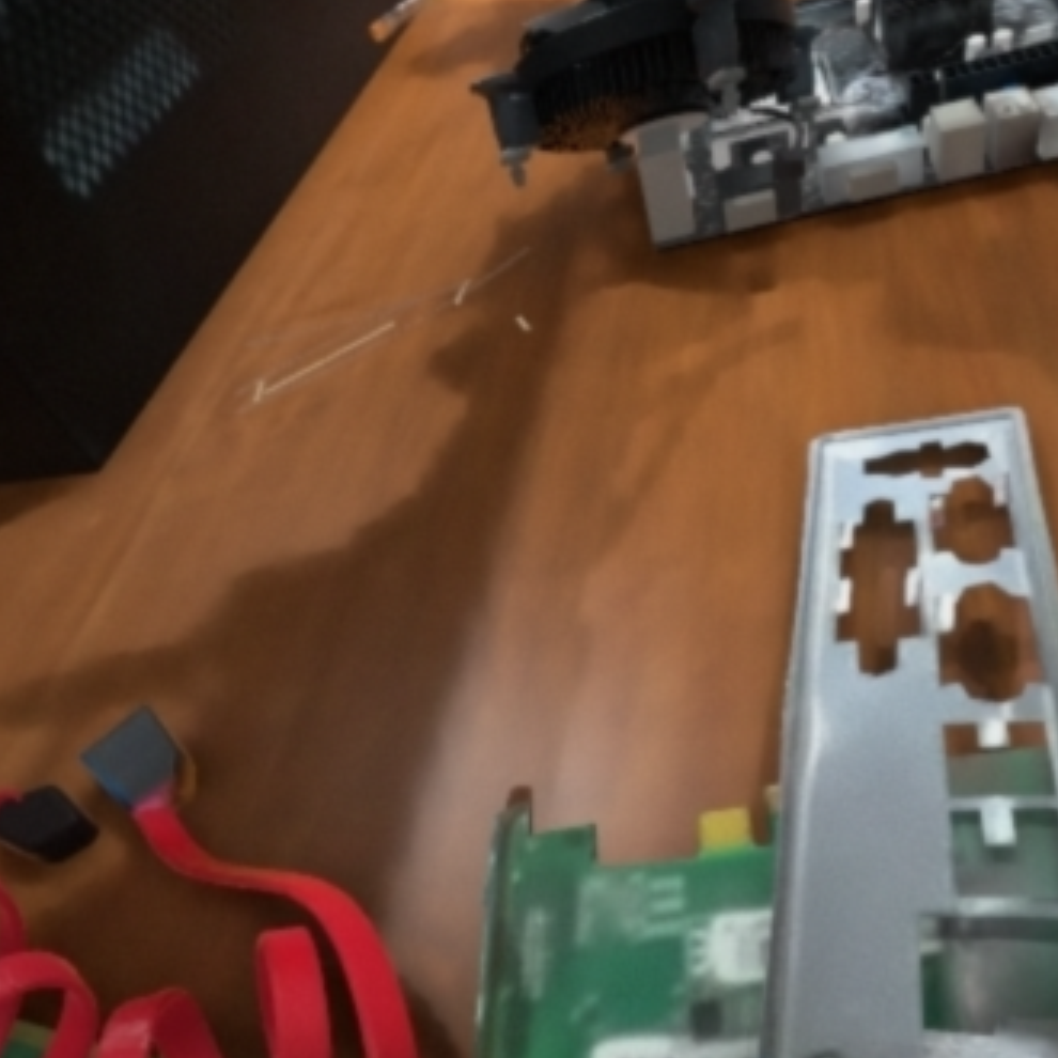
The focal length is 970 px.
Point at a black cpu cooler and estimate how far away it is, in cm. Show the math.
Position in the image: (613, 36)
Opposite edges: (468, 87), (796, 19)
Span in pixels = √((796 − 468)² + (87 − 19)²) = 335 px
True span ≈ 10.5 cm
Distance from the camera = focal length × true span ÷ span in pixels = 970 × 10.5 ÷ 335 = 30.4 cm
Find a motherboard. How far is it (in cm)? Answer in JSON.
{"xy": [905, 120], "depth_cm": 34.0}
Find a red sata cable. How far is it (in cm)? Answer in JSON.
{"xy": [11, 969], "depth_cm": 17.1}
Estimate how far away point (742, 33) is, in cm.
29.3
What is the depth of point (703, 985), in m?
0.147
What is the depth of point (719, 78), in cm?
27.8
